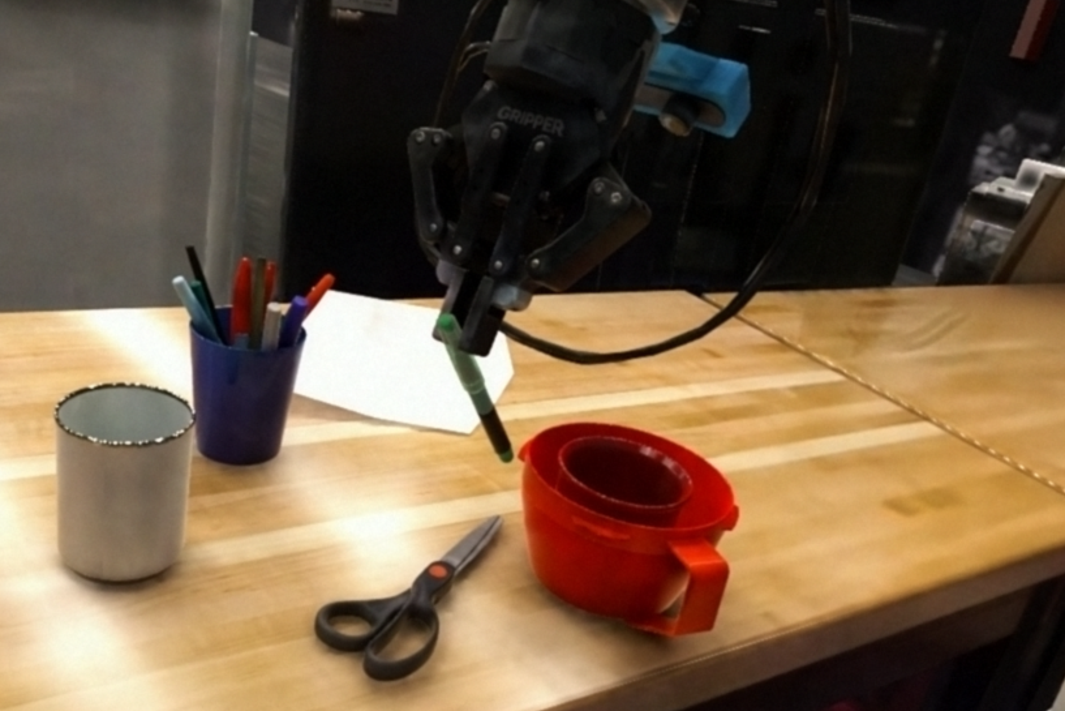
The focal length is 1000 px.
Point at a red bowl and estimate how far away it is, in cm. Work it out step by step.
Location: (622, 565)
Edge pixels: (521, 501), (716, 547)
Size in the image = √((716 − 521)² + (547 − 501)²) = 200 px
True size ≈ 12.3 cm
Distance from the camera = focal length × true size ÷ size in the image = 1000 × 12.3 ÷ 200 = 61.5 cm
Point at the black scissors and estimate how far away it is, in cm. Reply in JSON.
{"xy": [396, 612], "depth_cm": 58.3}
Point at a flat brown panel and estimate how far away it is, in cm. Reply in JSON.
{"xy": [1060, 232], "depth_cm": 174.5}
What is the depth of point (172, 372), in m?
0.835
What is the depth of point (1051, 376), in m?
1.287
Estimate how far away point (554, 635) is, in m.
0.606
